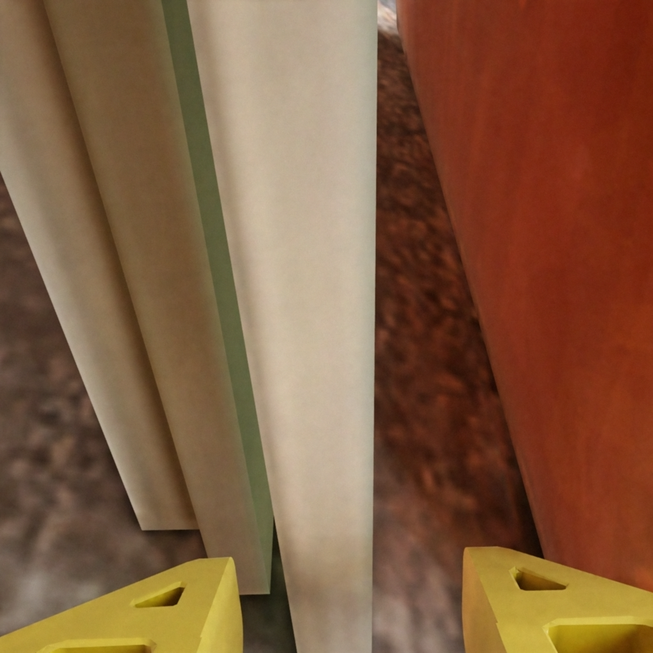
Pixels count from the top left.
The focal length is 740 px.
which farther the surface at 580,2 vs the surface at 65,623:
surface at 580,2
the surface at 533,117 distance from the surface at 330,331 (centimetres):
7.7
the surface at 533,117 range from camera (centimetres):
12.5
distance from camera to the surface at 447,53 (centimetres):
20.8
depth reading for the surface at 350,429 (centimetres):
7.7
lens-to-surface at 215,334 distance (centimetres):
8.3
